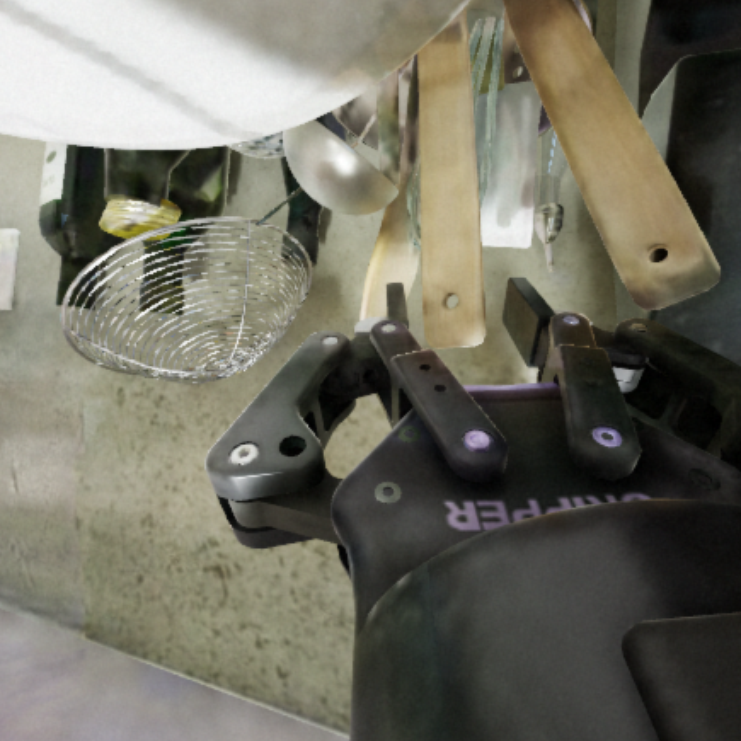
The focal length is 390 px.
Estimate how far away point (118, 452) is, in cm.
37.8
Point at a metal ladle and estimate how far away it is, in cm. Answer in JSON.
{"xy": [338, 167], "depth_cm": 15.2}
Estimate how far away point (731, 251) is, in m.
0.138
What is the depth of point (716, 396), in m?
0.097
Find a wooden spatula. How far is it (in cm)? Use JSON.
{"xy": [455, 176], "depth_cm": 16.6}
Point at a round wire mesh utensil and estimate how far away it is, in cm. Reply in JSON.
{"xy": [229, 365], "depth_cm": 23.0}
